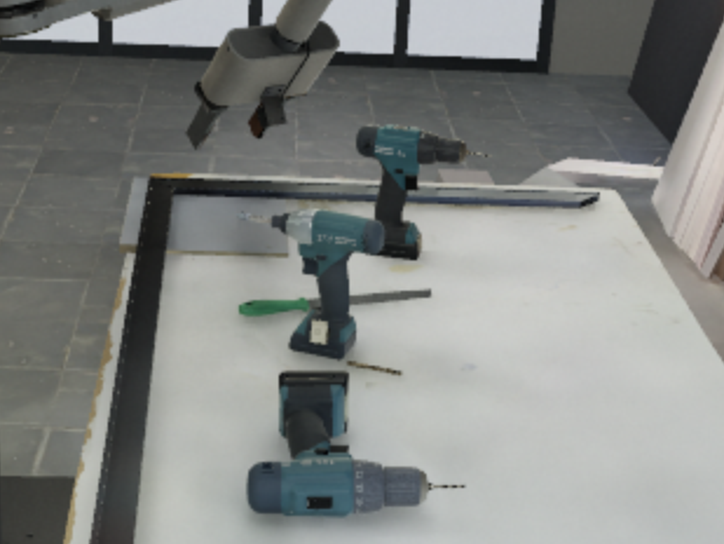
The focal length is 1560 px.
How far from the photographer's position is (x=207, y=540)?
5.516 ft

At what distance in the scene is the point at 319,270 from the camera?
6.917 feet

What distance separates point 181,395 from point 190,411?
48 mm

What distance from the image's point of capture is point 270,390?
79.90 inches

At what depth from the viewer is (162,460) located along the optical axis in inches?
72.44

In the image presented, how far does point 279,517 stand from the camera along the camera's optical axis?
1.735 metres

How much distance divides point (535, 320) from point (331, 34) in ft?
2.136

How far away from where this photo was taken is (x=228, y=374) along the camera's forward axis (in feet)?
6.785

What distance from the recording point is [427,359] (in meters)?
2.144

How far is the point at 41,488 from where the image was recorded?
2.669m

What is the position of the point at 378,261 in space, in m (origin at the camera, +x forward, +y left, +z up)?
(2.480, -0.026, 0.016)

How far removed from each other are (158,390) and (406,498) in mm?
434

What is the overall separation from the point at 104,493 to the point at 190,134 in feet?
1.452

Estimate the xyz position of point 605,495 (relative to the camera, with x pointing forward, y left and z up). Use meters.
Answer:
(1.818, -0.286, -0.263)

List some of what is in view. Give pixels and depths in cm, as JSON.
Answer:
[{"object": "teal cordless drill", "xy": [415, 151], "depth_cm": 242.4}, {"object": "teal impact driver", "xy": [322, 259], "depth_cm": 209.3}]
